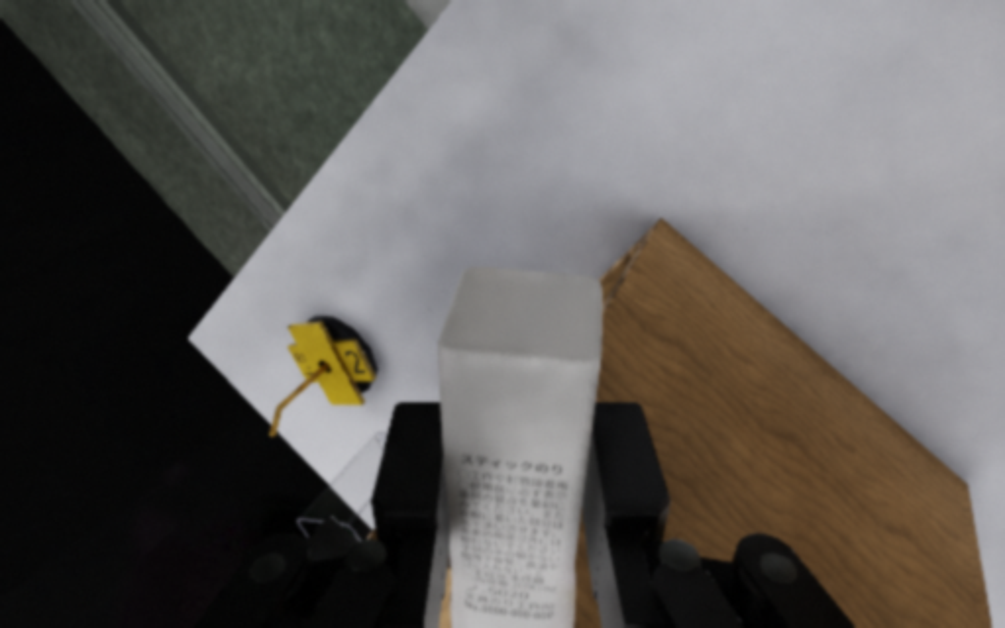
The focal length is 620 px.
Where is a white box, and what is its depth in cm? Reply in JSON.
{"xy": [530, 344], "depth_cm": 7.0}
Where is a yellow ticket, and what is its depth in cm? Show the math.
Position in the image: (344, 393)
Edge pixels: (304, 323), (349, 406)
Size in the image = sqrt((349 - 304)**2 + (406 - 323)**2) = 94 px
True size ~ 7.7 cm
Distance = focal length * true size / size in the image = 620 * 7.7 / 94 = 50.8 cm
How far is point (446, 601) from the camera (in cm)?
16.4
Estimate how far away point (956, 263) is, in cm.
26.7
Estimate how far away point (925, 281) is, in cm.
27.7
